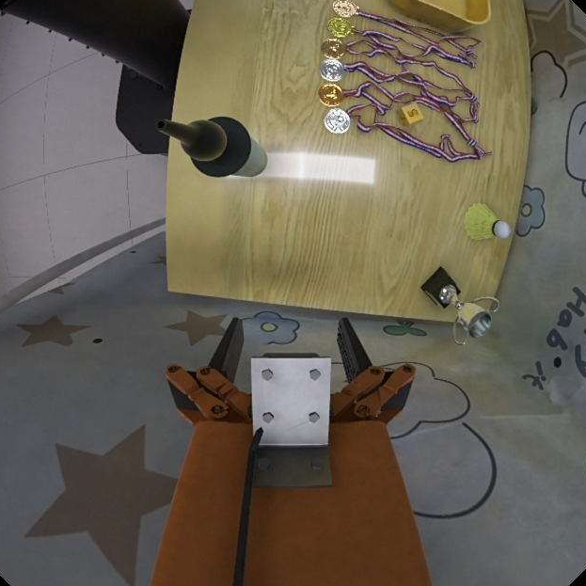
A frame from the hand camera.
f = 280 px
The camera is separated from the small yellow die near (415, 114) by 307 millimetres.
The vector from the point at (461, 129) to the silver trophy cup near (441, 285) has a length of 251 millimetres.
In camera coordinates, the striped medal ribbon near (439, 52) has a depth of 275 millimetres.
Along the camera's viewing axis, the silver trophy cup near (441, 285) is 399 millimetres out.
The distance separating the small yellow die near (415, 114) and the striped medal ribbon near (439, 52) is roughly 141 millimetres.
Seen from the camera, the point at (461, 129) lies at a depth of 323 millimetres.
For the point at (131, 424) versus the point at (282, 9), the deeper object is the point at (282, 9).
